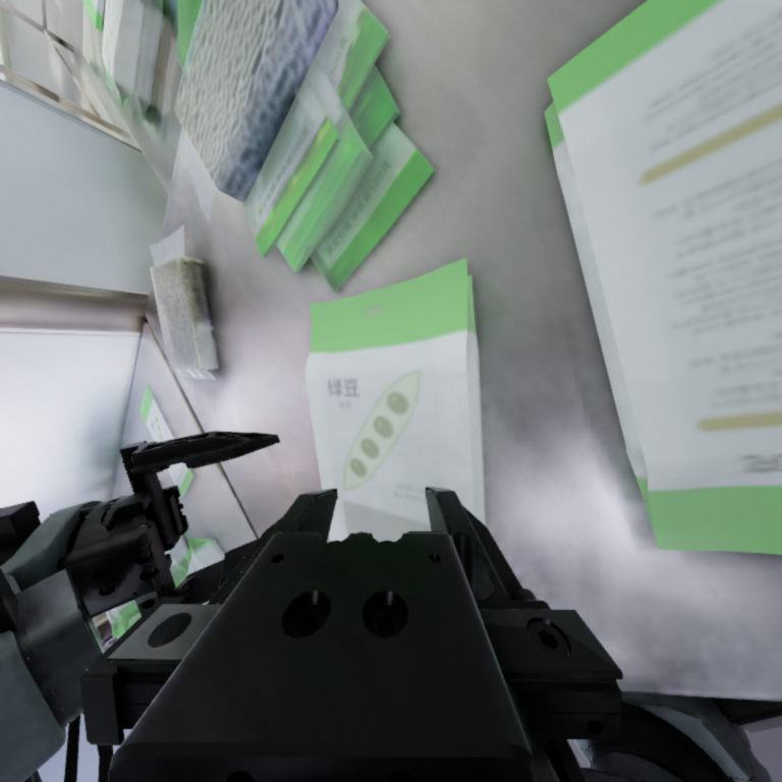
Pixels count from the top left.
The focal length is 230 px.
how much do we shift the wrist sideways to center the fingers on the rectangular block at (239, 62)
Left 125 mm.

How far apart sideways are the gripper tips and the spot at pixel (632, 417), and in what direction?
Right 153 mm.

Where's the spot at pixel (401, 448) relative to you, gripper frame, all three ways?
Right 13 mm / up 10 mm / forward 38 mm.

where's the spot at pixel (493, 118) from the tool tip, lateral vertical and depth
Right 76 mm / up 236 mm / forward 54 mm.

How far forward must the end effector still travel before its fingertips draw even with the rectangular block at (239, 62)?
102 mm.

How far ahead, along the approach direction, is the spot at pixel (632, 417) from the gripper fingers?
20 mm.

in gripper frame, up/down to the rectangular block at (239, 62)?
Up 329 mm.

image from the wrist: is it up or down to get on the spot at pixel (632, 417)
Up.

